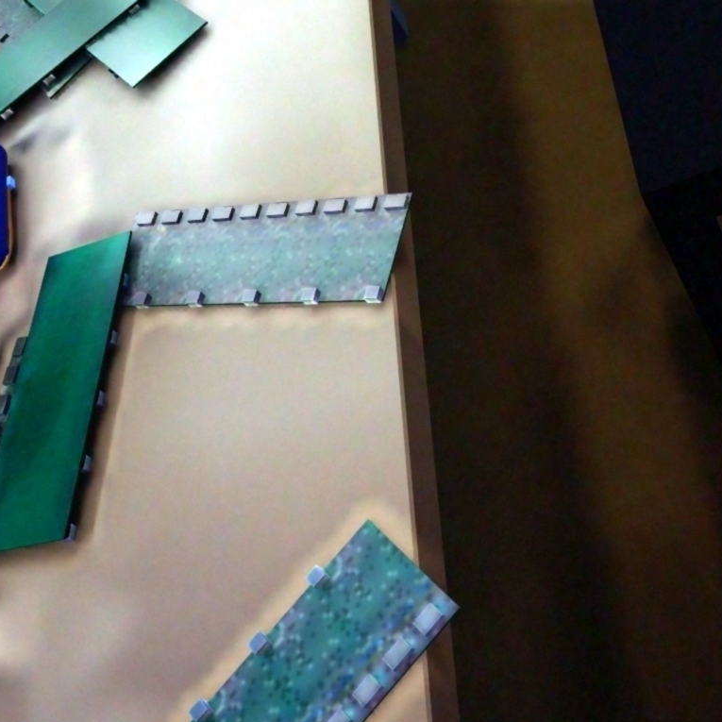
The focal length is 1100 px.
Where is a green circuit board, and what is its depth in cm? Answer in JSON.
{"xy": [127, 52], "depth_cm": 48.6}
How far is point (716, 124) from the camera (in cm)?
73.2
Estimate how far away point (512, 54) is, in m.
1.49
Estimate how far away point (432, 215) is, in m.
1.41
